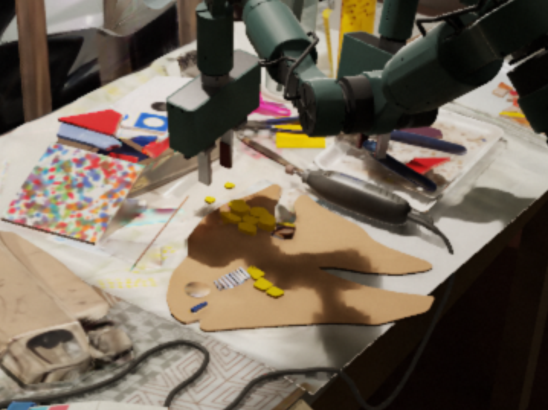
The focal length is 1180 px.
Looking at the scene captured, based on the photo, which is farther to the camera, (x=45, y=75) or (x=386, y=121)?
(x=45, y=75)

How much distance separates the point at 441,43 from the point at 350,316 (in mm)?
485

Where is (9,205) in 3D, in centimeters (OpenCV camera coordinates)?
(-35.4, 0.0, 157.2)

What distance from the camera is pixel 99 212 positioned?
5.084ft

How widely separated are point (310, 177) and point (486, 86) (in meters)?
0.502

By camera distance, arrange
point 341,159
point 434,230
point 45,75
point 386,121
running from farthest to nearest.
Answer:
point 45,75, point 341,159, point 434,230, point 386,121

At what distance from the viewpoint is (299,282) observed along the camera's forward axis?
1.463m

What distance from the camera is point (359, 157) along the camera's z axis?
1757 mm

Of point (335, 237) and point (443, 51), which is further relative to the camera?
point (335, 237)

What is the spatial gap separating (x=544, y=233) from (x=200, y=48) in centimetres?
96.7

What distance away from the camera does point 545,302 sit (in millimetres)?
2285

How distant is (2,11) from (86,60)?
35.5 cm

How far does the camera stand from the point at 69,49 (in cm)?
300.3

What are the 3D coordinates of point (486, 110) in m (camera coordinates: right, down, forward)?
(0.345, -0.154, 1.921)

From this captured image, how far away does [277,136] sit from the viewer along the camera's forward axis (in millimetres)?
1806

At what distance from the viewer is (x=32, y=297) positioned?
4.530 ft

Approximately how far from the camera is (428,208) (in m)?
1.608
